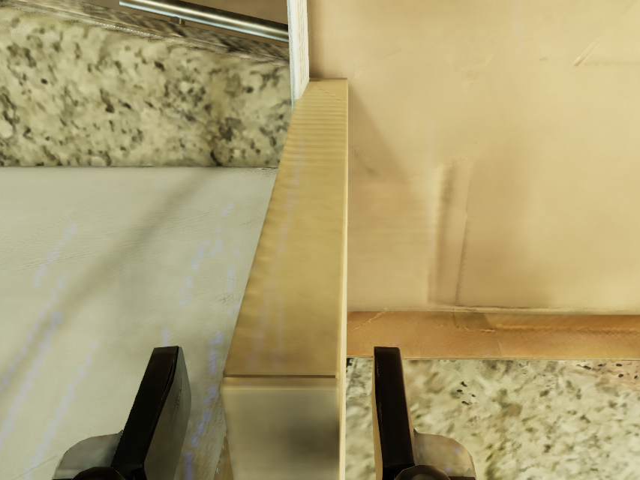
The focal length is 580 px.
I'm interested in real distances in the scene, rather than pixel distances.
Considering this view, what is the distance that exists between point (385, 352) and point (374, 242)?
0.236 metres

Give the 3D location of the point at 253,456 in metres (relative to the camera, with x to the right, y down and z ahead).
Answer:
(-0.016, 0.051, 0.137)

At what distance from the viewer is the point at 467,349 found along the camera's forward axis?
1.242ft

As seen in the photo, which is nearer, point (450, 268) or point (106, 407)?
point (106, 407)

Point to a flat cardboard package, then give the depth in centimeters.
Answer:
(289, 432), 13.3 centimeters

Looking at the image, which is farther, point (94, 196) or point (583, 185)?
point (583, 185)

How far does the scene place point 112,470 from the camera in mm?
112

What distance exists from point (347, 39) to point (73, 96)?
0.159 m

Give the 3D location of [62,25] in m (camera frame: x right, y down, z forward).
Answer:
(-0.137, -0.114, 0.316)

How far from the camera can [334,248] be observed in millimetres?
173

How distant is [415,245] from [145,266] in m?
0.185

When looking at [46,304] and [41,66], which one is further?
[41,66]

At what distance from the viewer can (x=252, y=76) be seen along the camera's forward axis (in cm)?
32.7

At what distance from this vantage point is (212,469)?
0.163 m

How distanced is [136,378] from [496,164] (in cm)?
24.2

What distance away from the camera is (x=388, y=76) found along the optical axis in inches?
12.63

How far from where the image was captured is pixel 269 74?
0.326 metres

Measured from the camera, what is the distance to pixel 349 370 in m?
0.441
